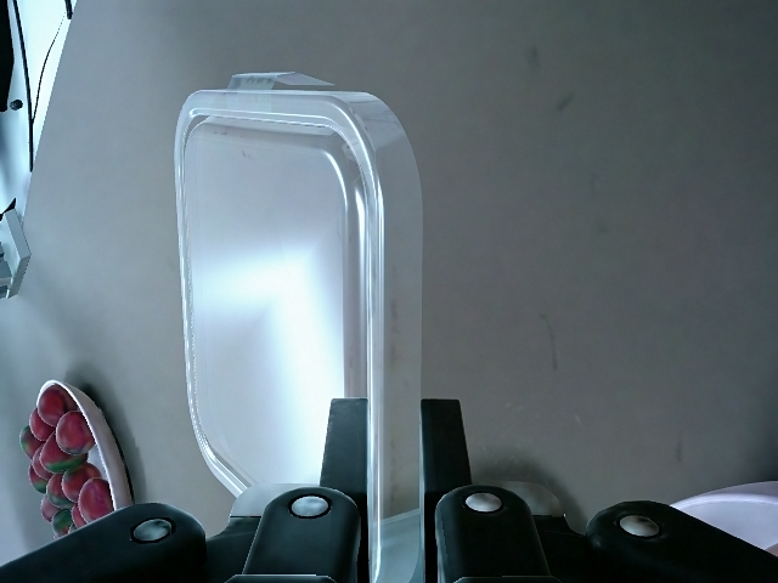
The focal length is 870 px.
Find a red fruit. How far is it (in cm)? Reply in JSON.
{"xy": [77, 426], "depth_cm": 65.0}
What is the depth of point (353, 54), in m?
0.366
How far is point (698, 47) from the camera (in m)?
0.245
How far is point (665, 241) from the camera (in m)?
0.264
